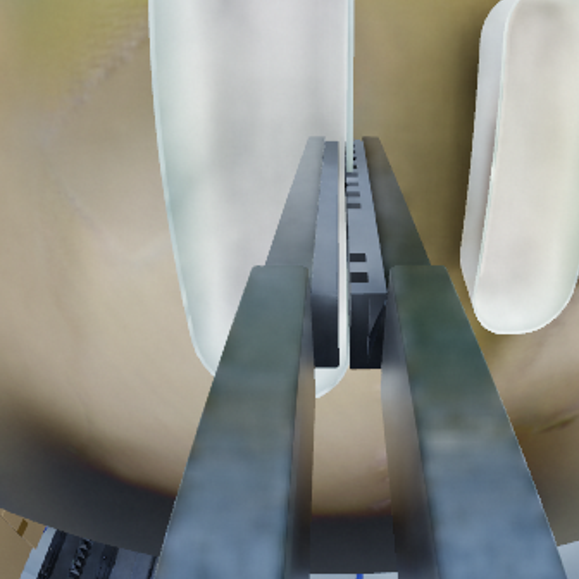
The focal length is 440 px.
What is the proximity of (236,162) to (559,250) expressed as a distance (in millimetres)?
109

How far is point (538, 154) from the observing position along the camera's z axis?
13.0cm

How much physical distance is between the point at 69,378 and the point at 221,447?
0.236 meters

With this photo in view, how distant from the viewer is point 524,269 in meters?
0.149

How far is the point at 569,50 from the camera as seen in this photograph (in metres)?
0.103

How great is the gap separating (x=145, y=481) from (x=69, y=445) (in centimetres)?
5.7

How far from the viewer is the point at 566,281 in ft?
0.413

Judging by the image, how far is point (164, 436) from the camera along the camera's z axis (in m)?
0.242

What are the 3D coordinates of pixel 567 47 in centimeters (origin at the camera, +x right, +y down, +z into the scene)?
(8.8, -7.4, 10.3)

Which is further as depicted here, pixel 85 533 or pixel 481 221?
pixel 85 533

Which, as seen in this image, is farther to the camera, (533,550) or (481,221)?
(481,221)

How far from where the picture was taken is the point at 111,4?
0.121m

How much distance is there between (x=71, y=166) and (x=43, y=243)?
44 mm

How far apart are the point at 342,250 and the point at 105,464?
0.253m

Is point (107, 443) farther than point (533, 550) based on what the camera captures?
Yes

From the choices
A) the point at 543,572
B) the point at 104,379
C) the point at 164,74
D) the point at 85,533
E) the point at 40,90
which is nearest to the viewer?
the point at 543,572

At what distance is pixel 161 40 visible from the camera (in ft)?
0.224

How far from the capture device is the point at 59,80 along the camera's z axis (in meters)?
0.138

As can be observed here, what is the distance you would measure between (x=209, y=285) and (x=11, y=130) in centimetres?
12.5

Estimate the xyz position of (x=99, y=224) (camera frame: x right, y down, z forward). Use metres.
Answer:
(-0.080, -0.024, 0.170)

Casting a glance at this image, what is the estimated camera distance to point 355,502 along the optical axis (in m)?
0.264

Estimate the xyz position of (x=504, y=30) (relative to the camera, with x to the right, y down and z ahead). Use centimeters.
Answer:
(5.2, -6.2, 8.4)

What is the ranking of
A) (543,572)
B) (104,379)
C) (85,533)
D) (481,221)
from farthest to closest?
(85,533) → (104,379) → (481,221) → (543,572)
